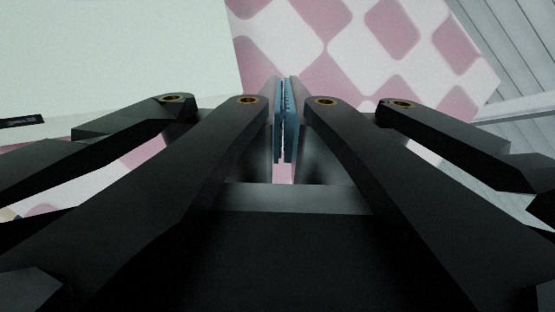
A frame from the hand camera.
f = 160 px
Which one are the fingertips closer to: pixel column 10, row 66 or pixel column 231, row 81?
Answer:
pixel column 231, row 81
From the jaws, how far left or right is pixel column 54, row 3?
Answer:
6.7 inches to the left
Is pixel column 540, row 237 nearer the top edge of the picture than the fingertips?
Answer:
no
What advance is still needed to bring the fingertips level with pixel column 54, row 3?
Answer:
2.0 inches
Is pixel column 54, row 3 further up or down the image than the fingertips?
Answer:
up
